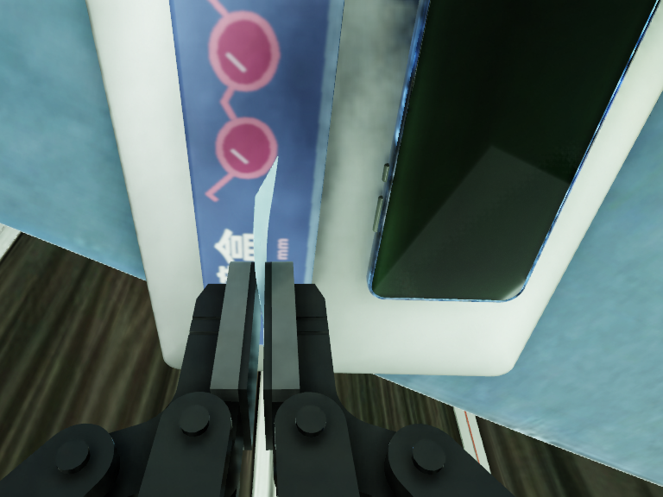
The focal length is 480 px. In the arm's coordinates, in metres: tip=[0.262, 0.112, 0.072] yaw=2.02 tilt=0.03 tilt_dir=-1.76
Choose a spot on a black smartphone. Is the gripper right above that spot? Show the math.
Black smartphone: at (519, 64)
Spot straight below the gripper: (272, 182)
Offset right in the image ≈ 0.084 m
Offset up in the image ≈ 0.031 m
Image right, in the arm's axes = (cos(yaw), sin(yaw)) = (cos(2.02), sin(2.02)) = (-0.434, 0.901)
Image up, in the arm's axes = (-sin(yaw), cos(yaw)) = (-0.901, -0.434)
Move = offset right * image right + offset up * image up = 0.084 * (-0.434, 0.901) + 0.031 * (-0.901, -0.434) = (-0.064, 0.062) m
Goal = tip + move = (0.262, 0.112) + (-0.064, 0.062) = (0.198, 0.174) m
Length of the move = sqrt((-0.064)^2 + 0.062^2) = 0.089 m
Lined up (within 0.02 m)? 0.089 >= 0.02, so no
